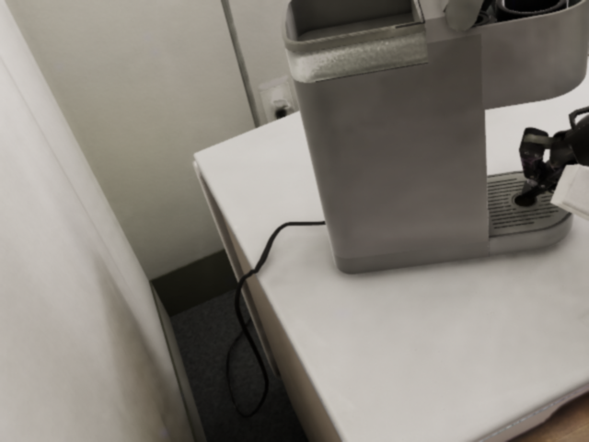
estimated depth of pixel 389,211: 68.3 cm.
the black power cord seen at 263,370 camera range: 97.0 cm.
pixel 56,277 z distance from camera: 70.3 cm.
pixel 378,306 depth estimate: 71.0 cm.
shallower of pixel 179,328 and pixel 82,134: Pixel 82,134.
